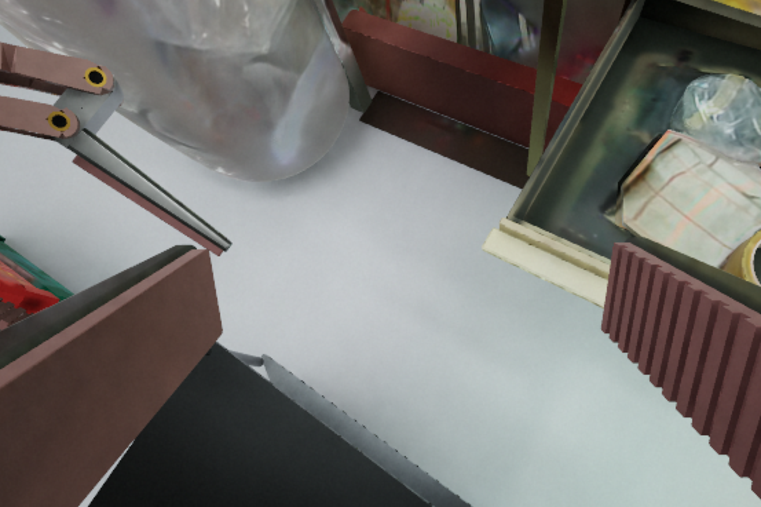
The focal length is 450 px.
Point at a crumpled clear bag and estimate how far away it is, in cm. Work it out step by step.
Location: (742, 105)
Edge pixels: (718, 150), (752, 81)
Apparent size = √((752 − 718)² + (150 − 81)²) = 77 px
Physical size ≈ 8.5 cm
Depth = focal length × physical size ÷ apparent size = 450 × 8.5 ÷ 77 = 49.7 cm
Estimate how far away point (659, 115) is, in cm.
52.4
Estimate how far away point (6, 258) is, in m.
1.114
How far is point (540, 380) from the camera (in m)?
0.935
